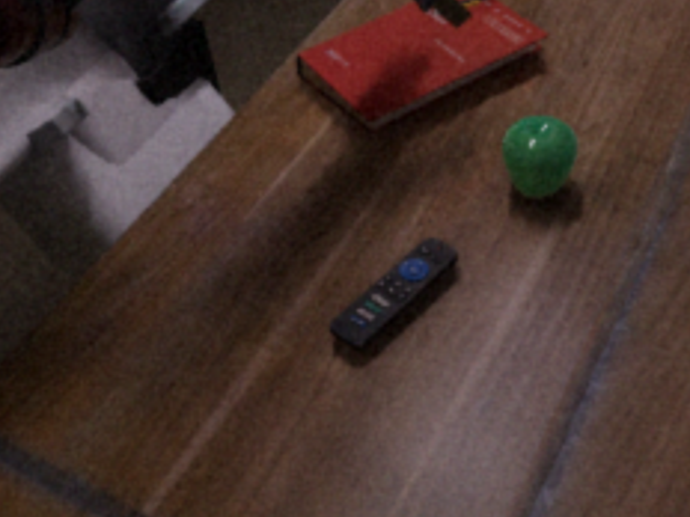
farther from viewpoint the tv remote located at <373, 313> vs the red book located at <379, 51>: The red book.
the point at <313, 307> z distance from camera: 92.7 cm.
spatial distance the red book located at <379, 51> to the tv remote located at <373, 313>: 36.5 cm.
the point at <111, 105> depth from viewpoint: 131.8 cm.
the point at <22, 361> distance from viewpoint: 92.3 cm.
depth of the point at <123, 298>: 96.2 cm.
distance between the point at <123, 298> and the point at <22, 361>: 10.8 cm.
